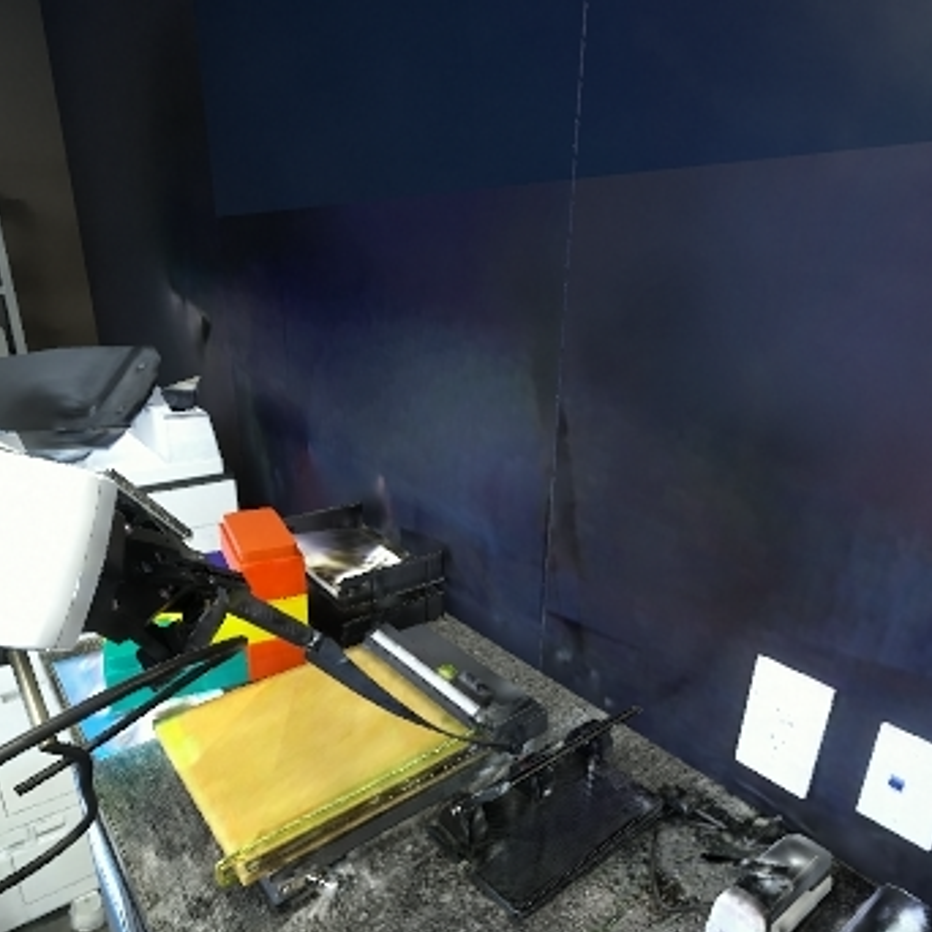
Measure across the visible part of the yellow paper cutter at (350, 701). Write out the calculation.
True size ≈ 42.2 cm
Edges: (199, 810), (441, 637)
Size in pixels = √((441 − 199)² + (810 − 637)²) = 297 px
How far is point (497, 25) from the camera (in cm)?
87.4
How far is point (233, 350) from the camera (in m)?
1.805
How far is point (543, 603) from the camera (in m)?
1.049
